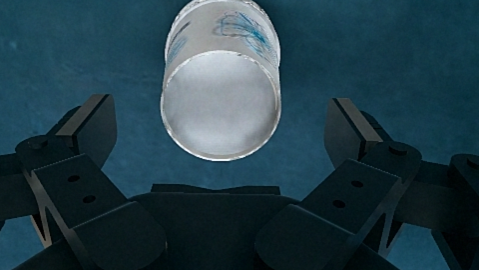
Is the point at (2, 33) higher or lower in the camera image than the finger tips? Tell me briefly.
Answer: The point at (2, 33) is higher in the camera image.
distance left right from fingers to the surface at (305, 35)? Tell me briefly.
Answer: Estimate: 5.5 centimetres right.
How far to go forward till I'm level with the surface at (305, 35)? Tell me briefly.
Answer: Approx. 10.6 centimetres.
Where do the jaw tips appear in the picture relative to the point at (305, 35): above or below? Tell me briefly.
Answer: In the picture, the jaw tips are below the point at (305, 35).
